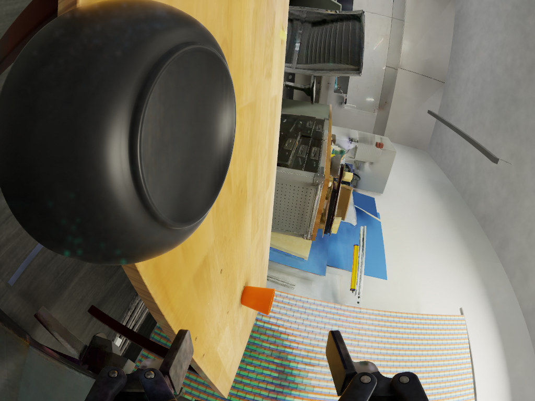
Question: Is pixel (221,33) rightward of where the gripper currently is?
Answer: No

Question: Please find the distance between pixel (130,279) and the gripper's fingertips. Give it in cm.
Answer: 13.8 centimetres

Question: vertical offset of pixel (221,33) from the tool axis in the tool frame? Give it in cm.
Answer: 26.6 centimetres up

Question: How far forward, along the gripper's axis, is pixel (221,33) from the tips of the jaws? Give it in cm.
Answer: 12.2 centimetres

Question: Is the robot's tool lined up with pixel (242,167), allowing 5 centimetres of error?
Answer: No

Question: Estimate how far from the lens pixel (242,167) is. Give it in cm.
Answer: 40.9 centimetres

